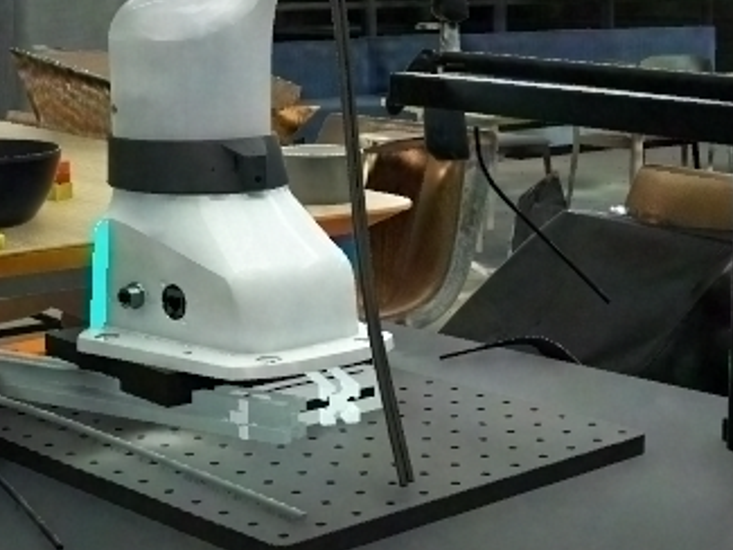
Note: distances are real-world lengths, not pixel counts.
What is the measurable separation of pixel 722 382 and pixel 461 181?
84.2 centimetres

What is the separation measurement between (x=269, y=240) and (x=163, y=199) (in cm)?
7.9

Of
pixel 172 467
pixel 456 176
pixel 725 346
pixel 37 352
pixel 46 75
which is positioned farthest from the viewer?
pixel 456 176

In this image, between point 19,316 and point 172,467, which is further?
point 19,316

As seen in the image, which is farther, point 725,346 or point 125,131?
point 725,346

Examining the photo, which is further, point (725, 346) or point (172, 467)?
point (725, 346)

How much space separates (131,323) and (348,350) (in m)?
0.15

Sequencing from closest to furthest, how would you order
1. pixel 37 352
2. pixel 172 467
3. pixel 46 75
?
pixel 172 467 → pixel 37 352 → pixel 46 75

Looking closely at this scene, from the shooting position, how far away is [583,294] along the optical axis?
5.493ft

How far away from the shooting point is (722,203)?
186.6 centimetres

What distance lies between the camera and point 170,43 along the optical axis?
3.489 ft

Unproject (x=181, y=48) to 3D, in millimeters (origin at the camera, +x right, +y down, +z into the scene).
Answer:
(-121, -149, 1063)

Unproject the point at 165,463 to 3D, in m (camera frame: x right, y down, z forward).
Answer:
(-0.118, 0.111, 0.968)

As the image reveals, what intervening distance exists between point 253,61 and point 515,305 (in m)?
0.70

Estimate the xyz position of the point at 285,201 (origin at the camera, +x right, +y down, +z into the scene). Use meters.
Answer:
(-0.055, -0.050, 1.094)

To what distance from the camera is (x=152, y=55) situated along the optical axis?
3.503 ft

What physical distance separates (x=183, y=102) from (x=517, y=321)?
0.71 meters

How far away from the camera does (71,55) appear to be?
2357mm

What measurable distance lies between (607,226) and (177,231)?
31.08 inches

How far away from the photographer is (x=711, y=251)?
1.62 m

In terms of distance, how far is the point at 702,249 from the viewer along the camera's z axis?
1.63 metres

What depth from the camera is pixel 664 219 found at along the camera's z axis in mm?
1925

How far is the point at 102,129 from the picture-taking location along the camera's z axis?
2.14 meters
